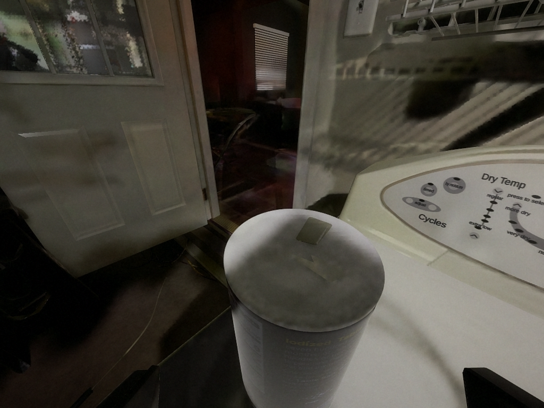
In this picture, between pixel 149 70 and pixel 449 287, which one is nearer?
pixel 449 287

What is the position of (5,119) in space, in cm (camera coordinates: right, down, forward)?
(-99.5, -31.6, 75.5)

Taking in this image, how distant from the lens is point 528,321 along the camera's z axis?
21.9 cm

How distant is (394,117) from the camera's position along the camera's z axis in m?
0.534

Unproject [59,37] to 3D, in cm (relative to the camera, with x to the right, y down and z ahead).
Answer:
(-80.6, -63.1, 76.7)

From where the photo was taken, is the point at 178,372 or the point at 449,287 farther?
the point at 449,287

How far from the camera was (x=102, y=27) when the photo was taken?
830 mm

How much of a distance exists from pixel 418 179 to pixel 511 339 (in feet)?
0.647

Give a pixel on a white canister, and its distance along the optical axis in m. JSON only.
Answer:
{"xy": [299, 339], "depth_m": 0.082}

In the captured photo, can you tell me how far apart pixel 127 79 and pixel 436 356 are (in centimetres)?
131.5

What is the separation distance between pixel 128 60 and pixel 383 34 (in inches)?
41.04

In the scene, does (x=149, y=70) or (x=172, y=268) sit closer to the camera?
(x=149, y=70)

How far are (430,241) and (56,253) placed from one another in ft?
4.914

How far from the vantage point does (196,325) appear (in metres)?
1.085

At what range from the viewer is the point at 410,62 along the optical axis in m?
0.474

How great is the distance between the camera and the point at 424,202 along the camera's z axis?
0.290 metres

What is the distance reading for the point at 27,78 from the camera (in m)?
0.748

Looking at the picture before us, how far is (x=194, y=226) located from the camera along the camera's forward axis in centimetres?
148.4
